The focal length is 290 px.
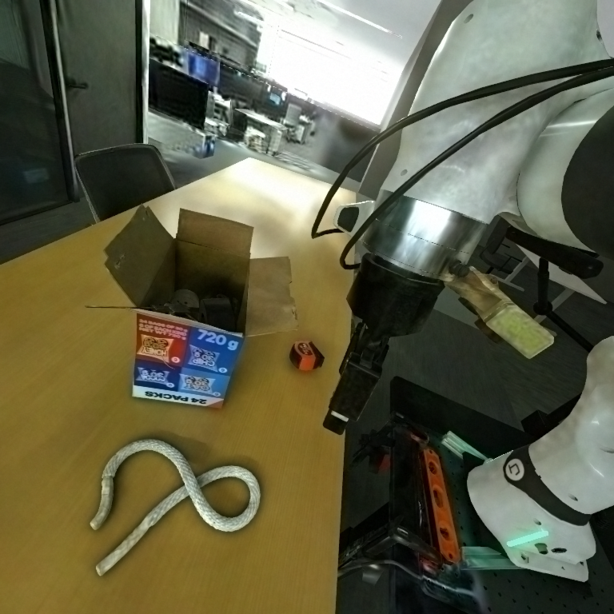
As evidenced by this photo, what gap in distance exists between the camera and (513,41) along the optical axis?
161mm

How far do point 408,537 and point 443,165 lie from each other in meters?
0.536

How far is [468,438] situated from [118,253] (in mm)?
852

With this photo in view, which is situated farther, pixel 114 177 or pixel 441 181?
pixel 114 177

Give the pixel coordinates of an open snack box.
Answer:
[203, 364]

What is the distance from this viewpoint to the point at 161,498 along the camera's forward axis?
46.2 cm

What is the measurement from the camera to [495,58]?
0.541 feet

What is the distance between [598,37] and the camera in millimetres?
176

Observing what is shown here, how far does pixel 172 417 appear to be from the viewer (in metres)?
0.563

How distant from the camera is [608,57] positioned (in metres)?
0.179

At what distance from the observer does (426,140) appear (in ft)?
0.632

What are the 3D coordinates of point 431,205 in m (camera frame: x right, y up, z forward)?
(0.084, 0.068, 0.196)

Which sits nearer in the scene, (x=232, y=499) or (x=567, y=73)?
(x=567, y=73)

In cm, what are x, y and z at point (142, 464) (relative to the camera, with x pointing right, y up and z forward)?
(-27.6, -26.5, 48.8)

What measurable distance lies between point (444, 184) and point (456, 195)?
0.034 ft

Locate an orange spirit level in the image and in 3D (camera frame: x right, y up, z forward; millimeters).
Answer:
[440, 516], at (239, -376, 523)

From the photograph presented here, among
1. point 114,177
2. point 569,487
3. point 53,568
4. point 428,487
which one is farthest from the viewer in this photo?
point 114,177

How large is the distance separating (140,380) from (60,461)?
0.156 m

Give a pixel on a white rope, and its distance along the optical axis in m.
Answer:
(229, 524), 0.451 m

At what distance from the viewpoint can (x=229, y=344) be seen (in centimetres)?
48.3
